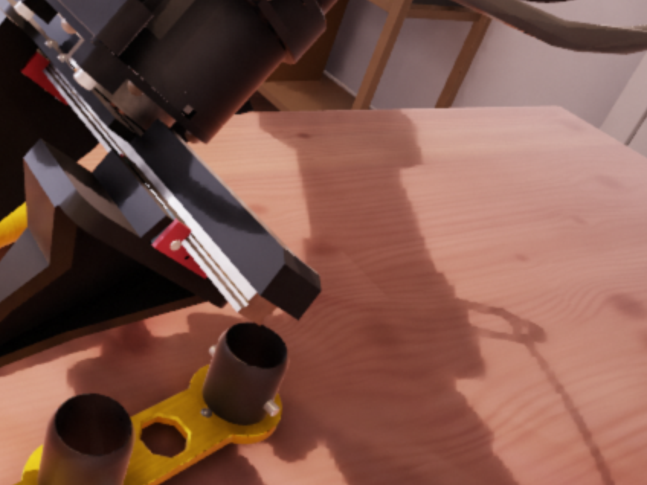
Operator: Would you say the yellow bracket at pixel (x=98, y=464) sits under 40 centimetres away from the camera?
Robot: Yes
Operator: Compute the depth of pixel (x=353, y=141) in camera coordinates.
Robot: 53.8 centimetres or so.
Operator: So how far away from us is pixel (x=415, y=345) in this picture?
Robot: 36.5 centimetres from the camera.
Operator: Tell me: pixel (x=528, y=406) or pixel (x=486, y=159), which is nearer the camera?
Robot: Should be pixel (x=528, y=406).
